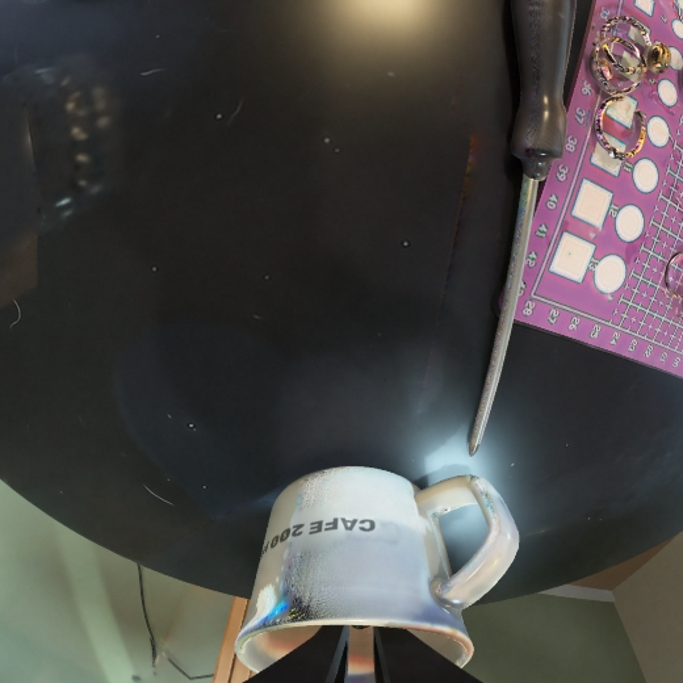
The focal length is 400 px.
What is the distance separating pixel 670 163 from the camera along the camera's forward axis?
9.4cm

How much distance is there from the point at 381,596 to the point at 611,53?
17.7cm

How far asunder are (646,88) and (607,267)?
6.5cm

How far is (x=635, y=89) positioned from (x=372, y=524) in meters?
0.167

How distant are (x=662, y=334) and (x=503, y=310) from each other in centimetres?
7.4

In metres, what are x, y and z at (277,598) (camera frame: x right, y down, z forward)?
(-0.020, 0.074, 0.099)

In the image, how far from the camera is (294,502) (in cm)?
13.7

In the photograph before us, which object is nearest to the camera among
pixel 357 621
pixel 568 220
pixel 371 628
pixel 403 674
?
pixel 403 674

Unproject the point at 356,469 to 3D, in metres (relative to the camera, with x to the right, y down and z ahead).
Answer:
(0.005, 0.048, 0.145)

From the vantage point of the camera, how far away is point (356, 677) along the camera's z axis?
0.400 feet

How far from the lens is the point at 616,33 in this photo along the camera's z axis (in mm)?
79

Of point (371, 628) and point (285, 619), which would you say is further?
point (371, 628)

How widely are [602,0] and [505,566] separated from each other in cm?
18.2

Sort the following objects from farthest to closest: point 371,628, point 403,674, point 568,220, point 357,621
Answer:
point 371,628 > point 568,220 > point 357,621 > point 403,674

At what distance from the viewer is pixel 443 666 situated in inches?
2.59

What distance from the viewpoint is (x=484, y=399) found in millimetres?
131

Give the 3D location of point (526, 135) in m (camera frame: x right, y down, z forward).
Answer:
(0.048, -0.055, 0.089)

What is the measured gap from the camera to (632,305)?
0.383 feet

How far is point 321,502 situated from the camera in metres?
0.131

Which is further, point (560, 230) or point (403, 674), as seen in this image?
point (560, 230)

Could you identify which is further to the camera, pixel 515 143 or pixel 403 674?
pixel 515 143

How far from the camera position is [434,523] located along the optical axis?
0.135 meters
